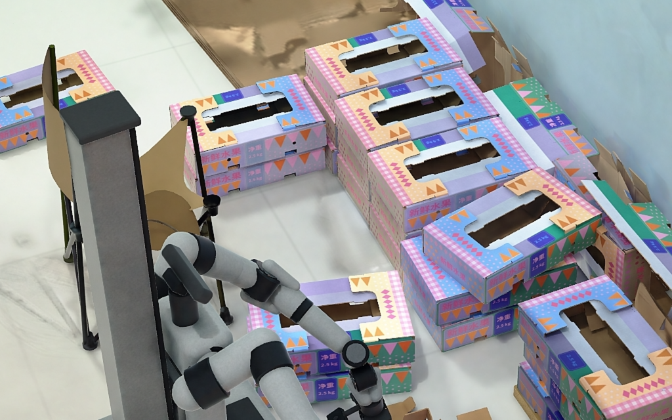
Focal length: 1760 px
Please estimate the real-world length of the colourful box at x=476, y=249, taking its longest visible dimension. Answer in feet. About 1.4 ft.
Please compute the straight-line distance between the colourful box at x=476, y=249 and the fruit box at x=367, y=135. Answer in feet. About 1.8 ft.
